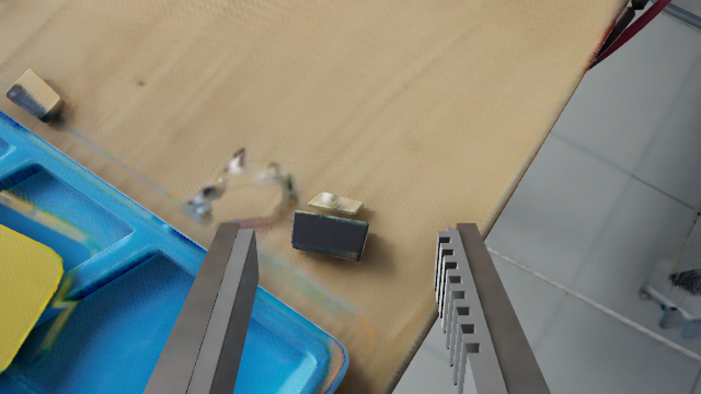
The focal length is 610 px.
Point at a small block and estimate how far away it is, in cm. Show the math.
Position in the image: (42, 108)
Edges: (17, 80), (53, 116)
Span in pixels = √((53 - 17)² + (116 - 80)²) = 51 px
Real span ≈ 1.3 cm
Distance from the camera = focal length × real span / span in pixels = 610 × 1.3 / 51 = 15.5 cm
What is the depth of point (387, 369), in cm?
12.5
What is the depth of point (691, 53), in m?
1.016
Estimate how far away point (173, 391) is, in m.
0.076
